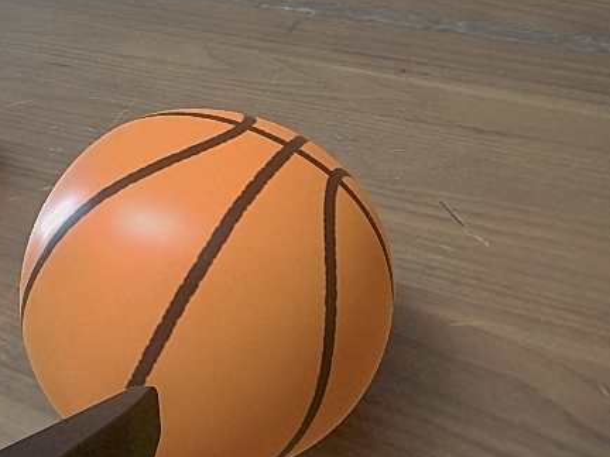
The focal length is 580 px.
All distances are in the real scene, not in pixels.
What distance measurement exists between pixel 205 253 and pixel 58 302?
40 millimetres

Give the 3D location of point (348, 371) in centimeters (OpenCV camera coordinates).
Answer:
(1.2, 4.0, 16.3)

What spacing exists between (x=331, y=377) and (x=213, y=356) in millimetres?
34

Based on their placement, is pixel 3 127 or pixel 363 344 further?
pixel 3 127

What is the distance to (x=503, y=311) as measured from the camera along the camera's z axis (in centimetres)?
25.0

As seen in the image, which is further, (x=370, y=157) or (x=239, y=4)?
(x=239, y=4)

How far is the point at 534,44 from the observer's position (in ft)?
1.325

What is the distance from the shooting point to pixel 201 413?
0.484 feet

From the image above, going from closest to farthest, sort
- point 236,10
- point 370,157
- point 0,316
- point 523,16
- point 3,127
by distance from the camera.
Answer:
point 0,316
point 370,157
point 3,127
point 523,16
point 236,10

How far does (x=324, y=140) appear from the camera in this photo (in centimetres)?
34.5

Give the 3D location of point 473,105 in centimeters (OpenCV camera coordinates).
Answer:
(10.6, -7.7, 35.9)

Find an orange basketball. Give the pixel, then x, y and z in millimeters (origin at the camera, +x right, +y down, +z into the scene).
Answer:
[274,357], at (-7, 32, 147)

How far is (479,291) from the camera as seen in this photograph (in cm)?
25.9

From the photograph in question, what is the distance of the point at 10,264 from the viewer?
296mm

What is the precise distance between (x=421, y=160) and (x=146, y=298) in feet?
0.718

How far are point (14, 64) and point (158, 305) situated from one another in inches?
14.36

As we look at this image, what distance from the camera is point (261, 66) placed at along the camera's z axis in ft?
1.338

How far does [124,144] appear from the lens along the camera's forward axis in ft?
0.535
